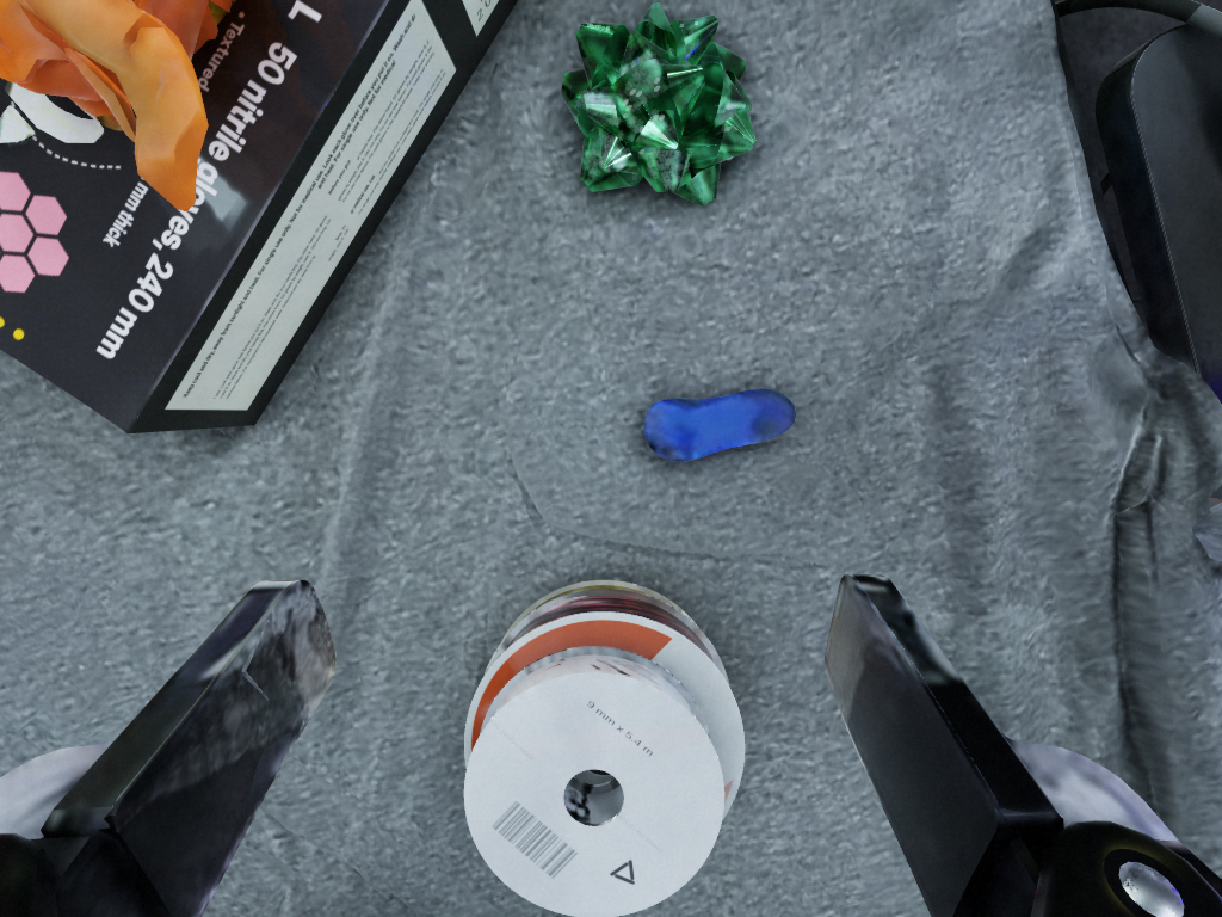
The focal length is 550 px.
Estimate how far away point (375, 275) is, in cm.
22.2
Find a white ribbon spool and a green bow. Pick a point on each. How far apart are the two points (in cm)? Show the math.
White ribbon spool: pixel (582, 841), depth ≈ 17.4 cm
Green bow: pixel (650, 118), depth ≈ 19.0 cm
Offset across the image ≈ 24.1 cm
Depth offset = 19.0 - 17.4 = 1.6 cm
Straight-line distance = √(offset across the image² + depth offset²) = √(24.1² + 1.6²) = 24.2 cm
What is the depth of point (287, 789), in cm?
24.4
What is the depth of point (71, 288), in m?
0.169
